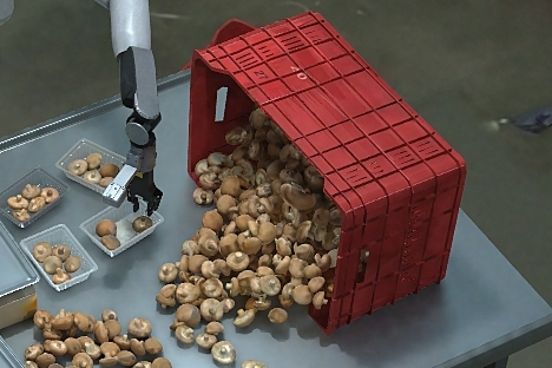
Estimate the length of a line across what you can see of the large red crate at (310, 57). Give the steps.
True size ≈ 71.0 cm
Edges: (219, 43), (428, 285)
Apparent size = √((428 - 219)² + (285 - 43)²) = 320 px
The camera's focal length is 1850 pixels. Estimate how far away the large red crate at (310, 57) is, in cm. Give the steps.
Depth = focal length × true size / apparent size = 1850 × 71.0 / 320 = 410.5 cm
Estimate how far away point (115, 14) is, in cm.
411.6
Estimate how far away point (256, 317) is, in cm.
412.0
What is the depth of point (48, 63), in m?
5.79
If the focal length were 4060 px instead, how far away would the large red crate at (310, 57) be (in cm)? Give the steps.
Depth = focal length × true size / apparent size = 4060 × 71.0 / 320 = 900.8 cm
